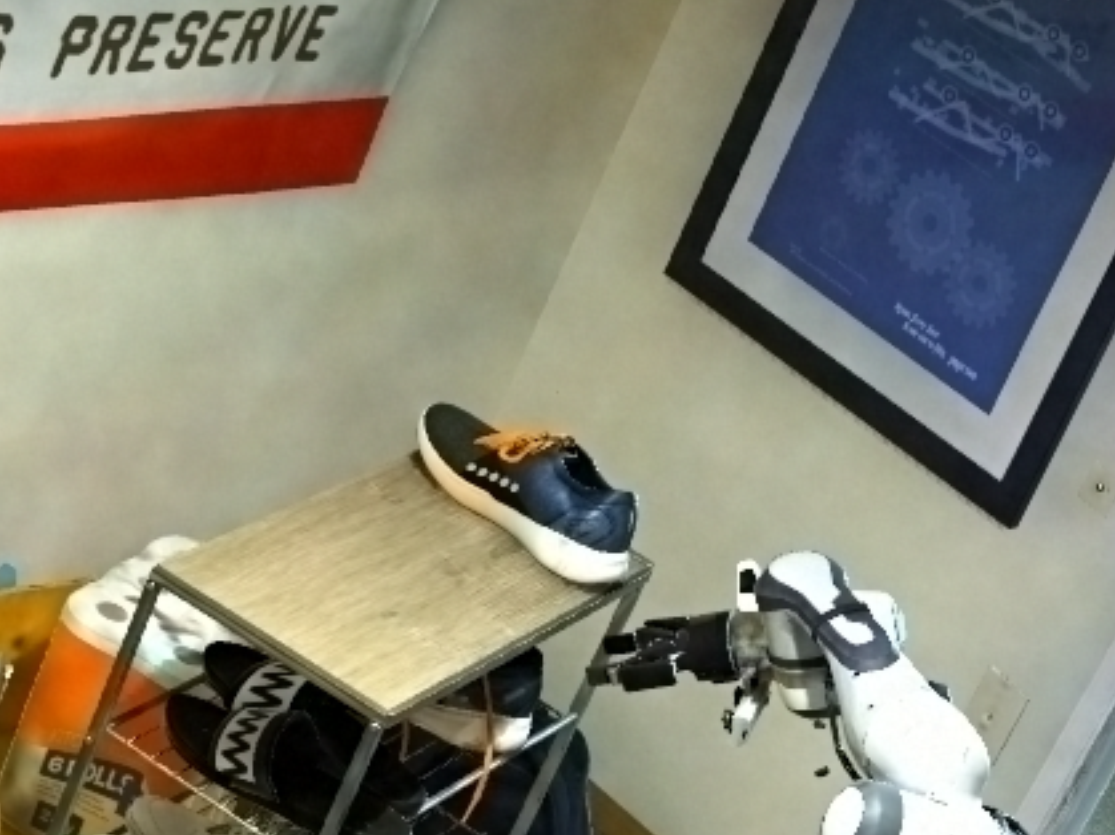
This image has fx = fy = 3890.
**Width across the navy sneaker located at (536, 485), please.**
0.13 meters

